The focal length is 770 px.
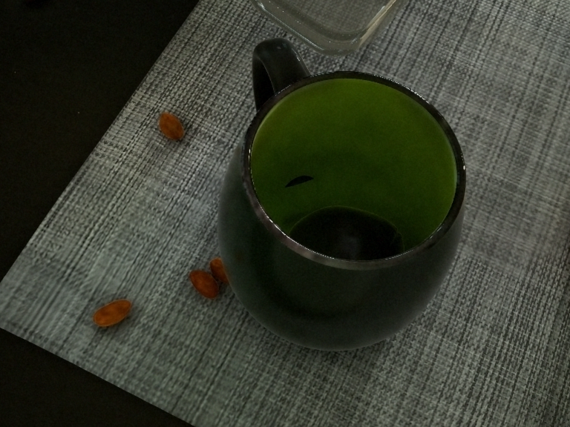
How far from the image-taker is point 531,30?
47.0cm

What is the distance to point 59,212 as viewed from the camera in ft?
1.293

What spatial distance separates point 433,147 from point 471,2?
0.191 metres

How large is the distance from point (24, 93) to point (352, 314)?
0.237 meters

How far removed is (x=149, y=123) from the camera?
0.421 m

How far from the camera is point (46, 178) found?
15.92 inches

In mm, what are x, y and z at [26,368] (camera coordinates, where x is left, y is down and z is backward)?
(119, 72, -360)

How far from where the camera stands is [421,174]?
1.158ft

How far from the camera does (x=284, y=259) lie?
28.1 cm

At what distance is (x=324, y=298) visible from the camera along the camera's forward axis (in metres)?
0.288

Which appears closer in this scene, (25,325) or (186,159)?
(25,325)

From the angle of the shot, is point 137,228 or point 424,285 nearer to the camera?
point 424,285

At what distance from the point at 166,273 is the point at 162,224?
0.027 meters

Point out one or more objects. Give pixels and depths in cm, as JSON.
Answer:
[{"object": "almond", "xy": [204, 278], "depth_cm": 37.9}]

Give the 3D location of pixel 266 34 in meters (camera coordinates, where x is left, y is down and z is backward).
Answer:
(0.011, -0.106, -0.455)

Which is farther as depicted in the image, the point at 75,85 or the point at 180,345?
the point at 75,85

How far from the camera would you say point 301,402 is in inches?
14.14

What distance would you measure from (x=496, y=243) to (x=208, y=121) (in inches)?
6.65
